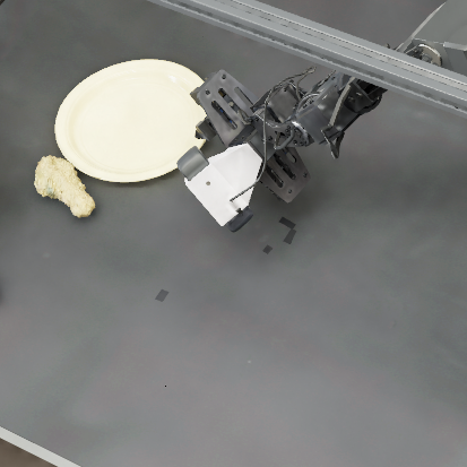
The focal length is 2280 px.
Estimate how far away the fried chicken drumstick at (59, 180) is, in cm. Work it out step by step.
Real size ≈ 7.6 cm
Opposite edges: (36, 167), (94, 202)
Apparent size = √((94 − 36)² + (202 − 167)²) = 68 px
Depth = focal length × real size / apparent size = 2280 × 7.6 / 68 = 254.8 cm
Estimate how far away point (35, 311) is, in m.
2.379
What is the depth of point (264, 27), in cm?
161.1
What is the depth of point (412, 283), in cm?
231.4
